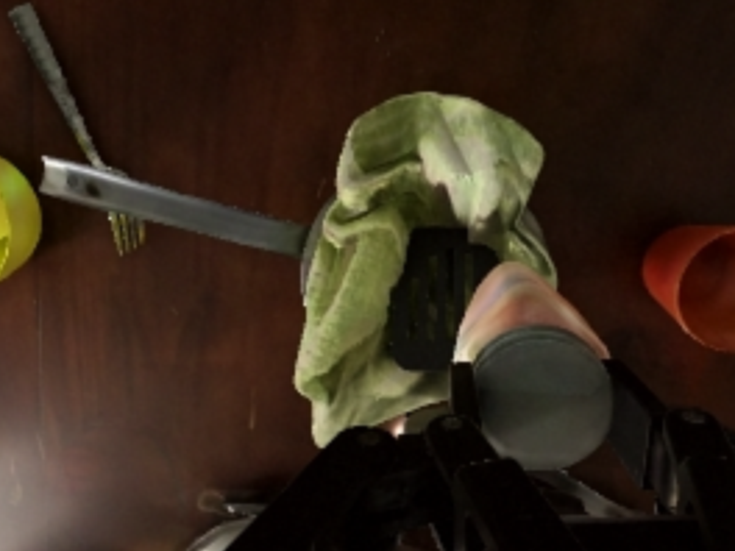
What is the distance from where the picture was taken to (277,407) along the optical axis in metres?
0.450

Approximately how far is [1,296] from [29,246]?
0.229 ft

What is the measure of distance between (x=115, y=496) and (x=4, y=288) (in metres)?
0.199

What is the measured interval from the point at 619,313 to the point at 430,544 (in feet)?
0.848

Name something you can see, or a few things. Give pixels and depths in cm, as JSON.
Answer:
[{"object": "light green cloth", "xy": [391, 190], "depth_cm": 31.0}]

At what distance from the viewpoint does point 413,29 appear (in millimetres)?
374

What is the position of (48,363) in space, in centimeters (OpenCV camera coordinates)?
(-25.5, 7.7, 47.5)

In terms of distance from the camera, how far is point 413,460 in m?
0.115

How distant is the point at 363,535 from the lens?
0.367 feet

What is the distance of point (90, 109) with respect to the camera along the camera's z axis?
425 millimetres

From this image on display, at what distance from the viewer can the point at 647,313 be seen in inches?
15.09

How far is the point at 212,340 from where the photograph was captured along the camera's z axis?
447 millimetres

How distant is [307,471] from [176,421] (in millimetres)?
402

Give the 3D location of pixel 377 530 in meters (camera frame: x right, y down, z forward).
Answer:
(0.004, 0.055, 0.111)

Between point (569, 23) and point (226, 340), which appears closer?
point (569, 23)

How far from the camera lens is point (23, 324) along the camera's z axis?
0.471 meters
